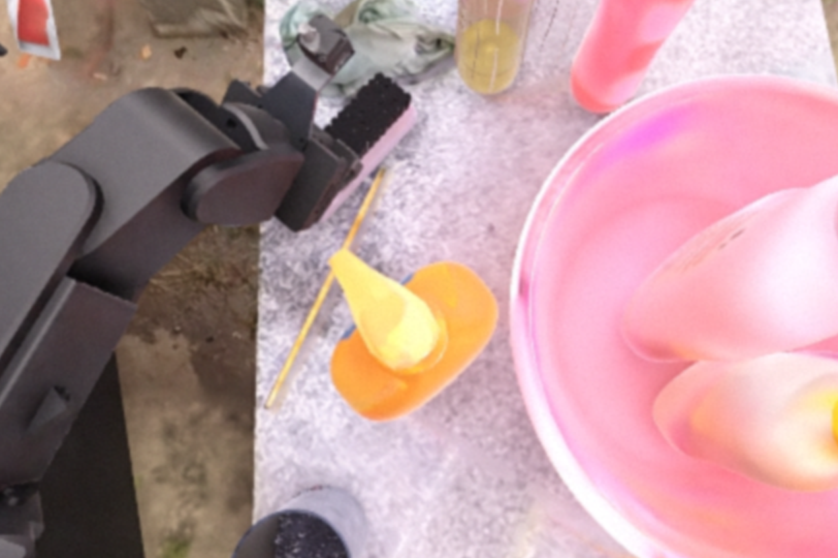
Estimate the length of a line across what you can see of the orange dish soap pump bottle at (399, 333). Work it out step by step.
Real span ≈ 8.1 cm
Edges: (341, 335), (492, 332)
Span in pixels = √((492 - 341)² + (335 - 332)²) = 151 px
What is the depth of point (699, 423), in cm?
35.9
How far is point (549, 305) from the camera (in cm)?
45.6
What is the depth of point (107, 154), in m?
0.274
